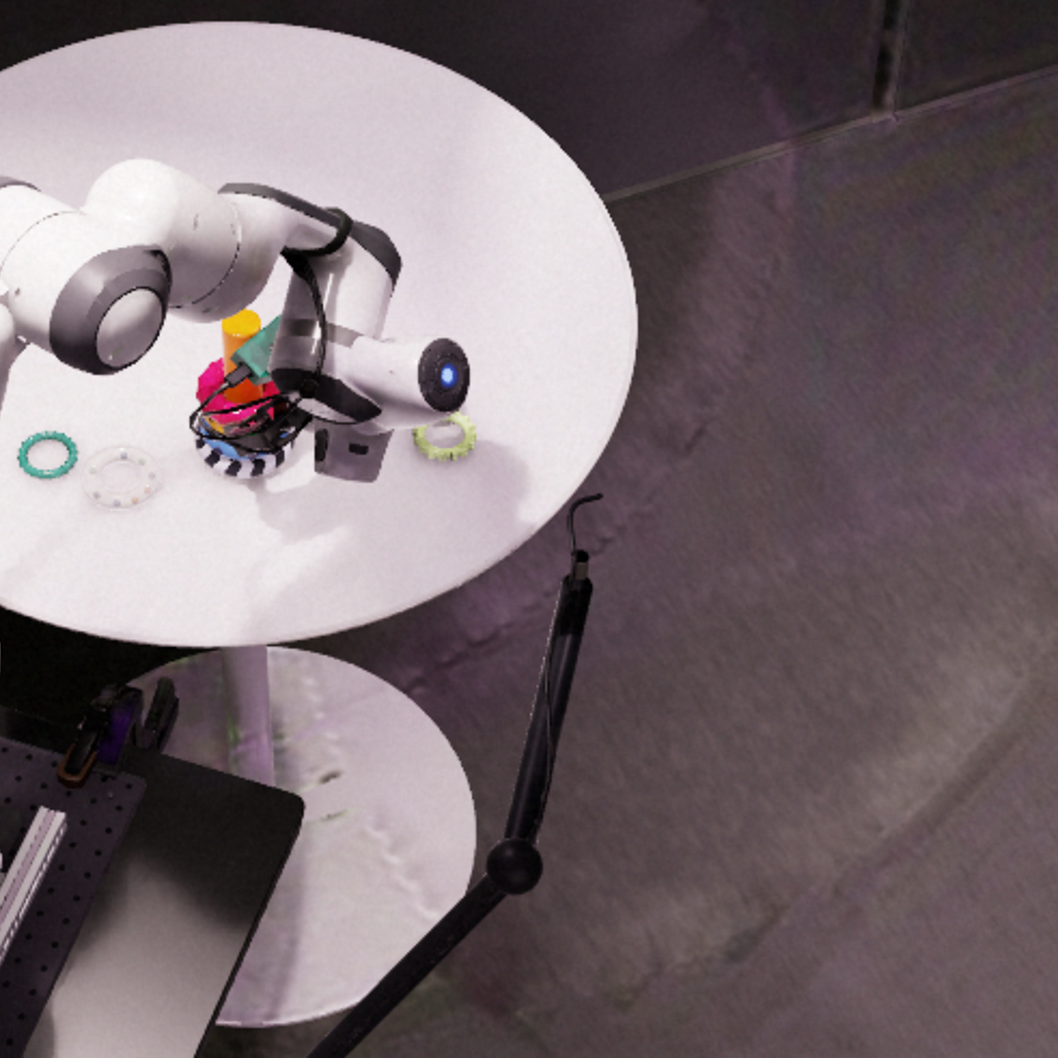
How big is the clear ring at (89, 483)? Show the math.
Actual size: about 8.3 cm
Edge pixels: (80, 476), (161, 476)
Size in the image = 161 - 80 = 81 px
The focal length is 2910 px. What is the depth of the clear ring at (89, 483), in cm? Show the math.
Depth = focal length * actual size / size in the image = 2910 * 8.3 / 81 = 298.2 cm
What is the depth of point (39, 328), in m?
2.32
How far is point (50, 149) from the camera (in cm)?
333.1
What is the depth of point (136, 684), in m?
4.14
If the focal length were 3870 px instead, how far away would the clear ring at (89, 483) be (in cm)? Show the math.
Depth = focal length * actual size / size in the image = 3870 * 8.3 / 81 = 396.6 cm
